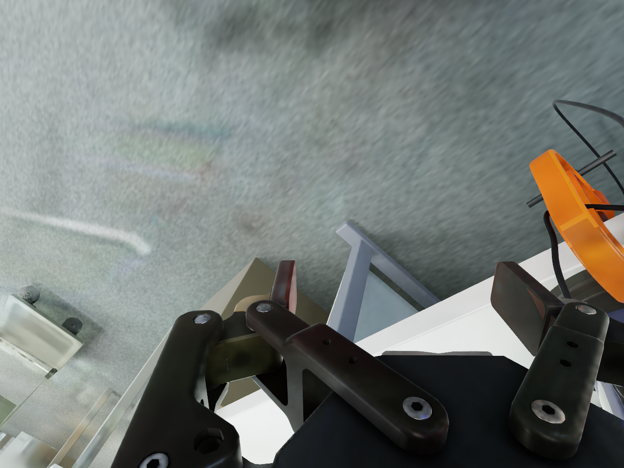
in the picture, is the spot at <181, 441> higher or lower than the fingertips The spot at <181, 441> is lower in the picture.
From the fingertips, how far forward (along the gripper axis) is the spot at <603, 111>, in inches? Close to 11 in.
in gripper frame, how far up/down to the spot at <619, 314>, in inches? The gripper should go 3 in down.
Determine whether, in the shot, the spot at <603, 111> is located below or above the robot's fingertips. In the shot, the spot at <603, 111> is above the robot's fingertips.
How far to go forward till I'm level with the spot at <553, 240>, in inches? The spot at <553, 240>: 3 in.
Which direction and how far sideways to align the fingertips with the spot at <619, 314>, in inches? Roughly 7 in right for the spot at <619, 314>.
